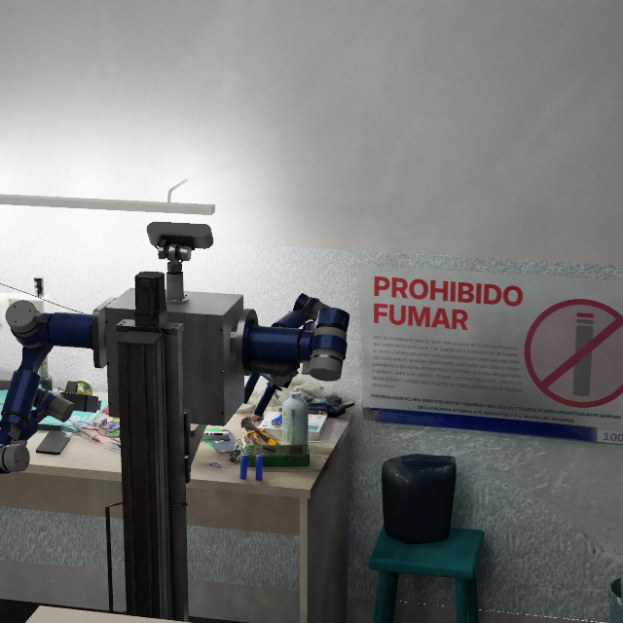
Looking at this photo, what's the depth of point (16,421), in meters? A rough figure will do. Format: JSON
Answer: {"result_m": 3.4}
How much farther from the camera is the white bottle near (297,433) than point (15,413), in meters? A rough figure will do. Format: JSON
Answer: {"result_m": 0.5}
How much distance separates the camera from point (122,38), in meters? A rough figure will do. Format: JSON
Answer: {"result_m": 4.1}
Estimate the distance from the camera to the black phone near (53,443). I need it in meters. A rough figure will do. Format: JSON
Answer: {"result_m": 4.0}
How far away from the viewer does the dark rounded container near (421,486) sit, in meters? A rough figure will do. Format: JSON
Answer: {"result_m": 4.1}
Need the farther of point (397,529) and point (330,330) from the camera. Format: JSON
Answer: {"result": "point (397,529)"}
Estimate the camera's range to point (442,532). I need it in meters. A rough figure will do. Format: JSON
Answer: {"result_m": 4.1}
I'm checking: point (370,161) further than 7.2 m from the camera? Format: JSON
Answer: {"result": false}
